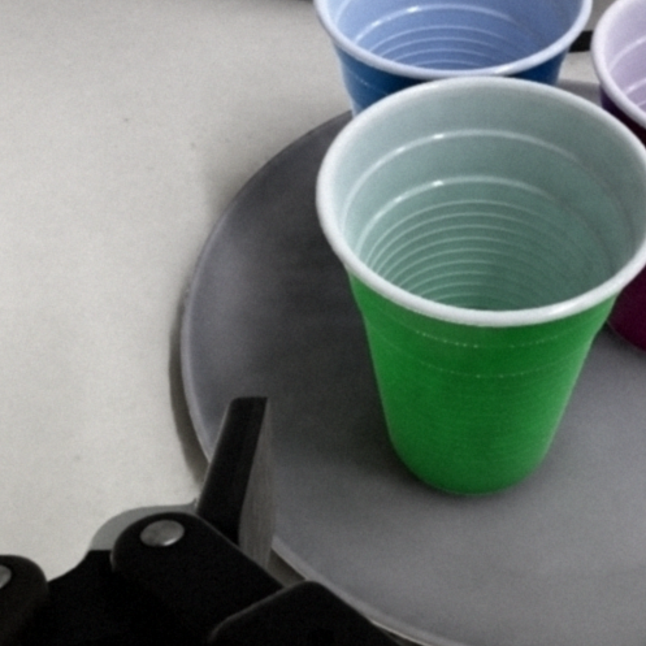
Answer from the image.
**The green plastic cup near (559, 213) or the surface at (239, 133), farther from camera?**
the surface at (239, 133)

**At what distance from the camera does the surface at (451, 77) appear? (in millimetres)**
~293 millimeters

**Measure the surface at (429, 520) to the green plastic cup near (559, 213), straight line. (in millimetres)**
~108 millimeters

